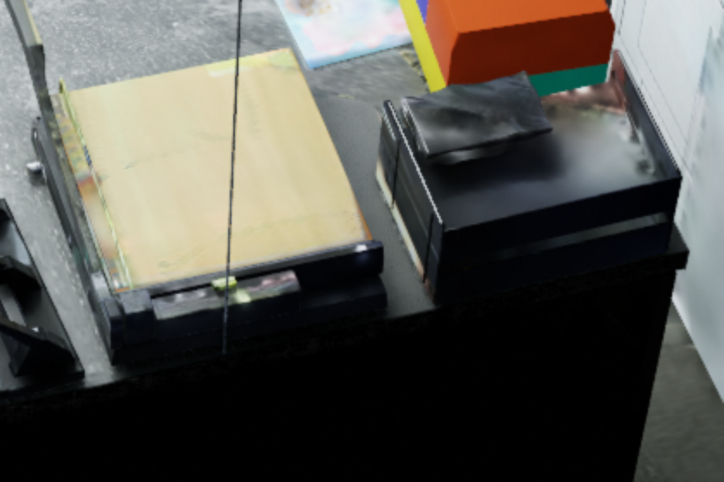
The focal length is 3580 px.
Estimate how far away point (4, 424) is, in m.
3.920
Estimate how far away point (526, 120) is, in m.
3.992
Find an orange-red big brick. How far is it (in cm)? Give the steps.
Position in the image: (562, 6)
Endpoints: (428, 37), (609, 10)
Size in pixels = sqrt((609 - 428)^2 + (37 - 10)^2) = 183 px
True size ≈ 20.9 cm
Distance from the camera = focal length * true size / size in pixels = 3580 * 20.9 / 183 = 408.9 cm
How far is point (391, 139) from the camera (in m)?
3.998
